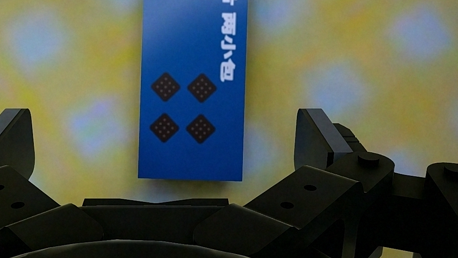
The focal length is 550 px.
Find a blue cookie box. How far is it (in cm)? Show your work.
Location: (174, 48)
Endpoints: (141, 53), (245, 56)
Size in the image = sqrt((245 - 141)^2 + (56 - 53)^2) = 104 px
Real size ≈ 4.6 cm
Distance = focal length * real size / size in the image = 550 * 4.6 / 104 = 24.3 cm
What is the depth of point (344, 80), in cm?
28.7
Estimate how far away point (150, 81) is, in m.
0.240
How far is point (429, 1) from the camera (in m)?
0.287
